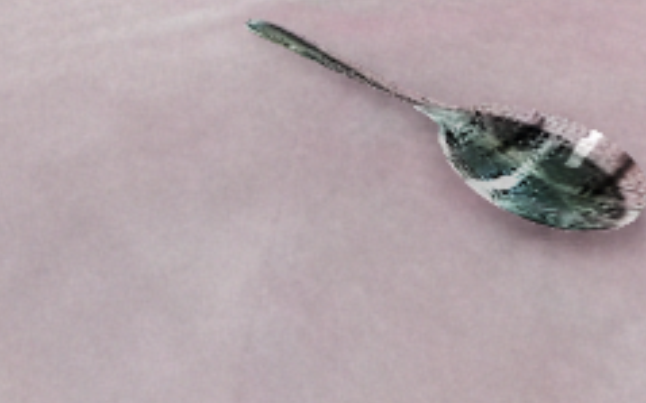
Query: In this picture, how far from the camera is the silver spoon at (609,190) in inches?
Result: 4.1
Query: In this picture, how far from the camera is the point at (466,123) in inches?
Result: 4.8
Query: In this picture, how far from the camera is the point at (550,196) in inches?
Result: 4.2
